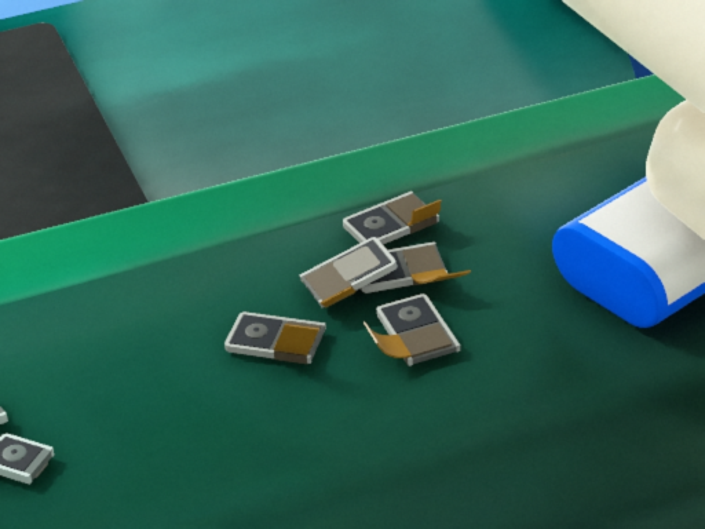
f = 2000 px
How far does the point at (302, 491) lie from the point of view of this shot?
Roughly 47.0 cm from the viewpoint.
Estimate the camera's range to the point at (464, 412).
Looks like 48.9 cm.
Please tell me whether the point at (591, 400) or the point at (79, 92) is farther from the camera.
The point at (79, 92) is further away.
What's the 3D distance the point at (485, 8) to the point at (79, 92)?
Just about 17.6 cm.
